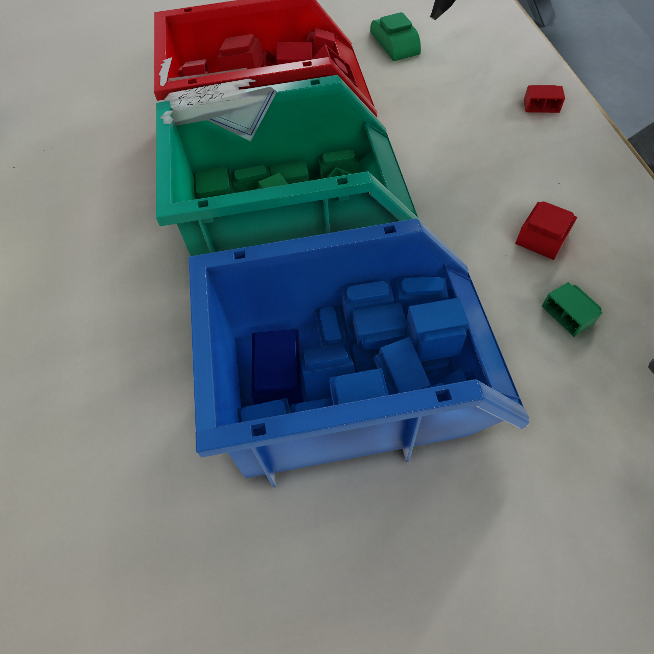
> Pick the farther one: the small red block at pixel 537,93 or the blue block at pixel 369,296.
The small red block lies farther out.
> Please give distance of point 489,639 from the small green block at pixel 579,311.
My estimate is 8.1 inches.
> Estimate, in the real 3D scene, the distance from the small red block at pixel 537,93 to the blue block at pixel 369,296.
11.6 inches
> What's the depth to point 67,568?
Point 67,568 sits about 11.3 inches away.
